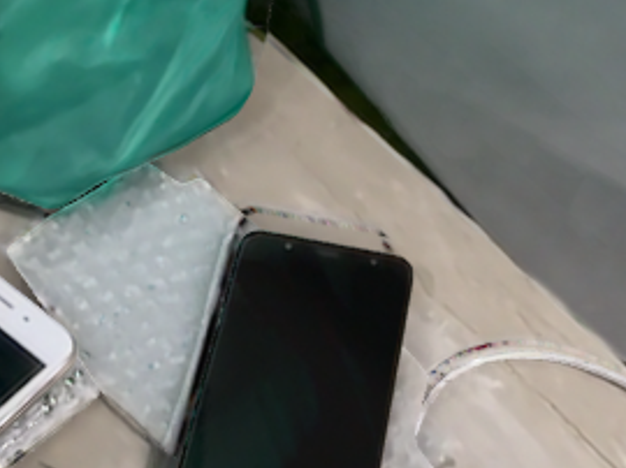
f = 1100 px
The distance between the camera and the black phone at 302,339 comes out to 44 cm.
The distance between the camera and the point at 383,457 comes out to 42 cm.
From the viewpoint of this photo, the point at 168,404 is 43 cm away.
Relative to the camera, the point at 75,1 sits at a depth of 42 cm.
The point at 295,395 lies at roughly 42 cm from the camera.
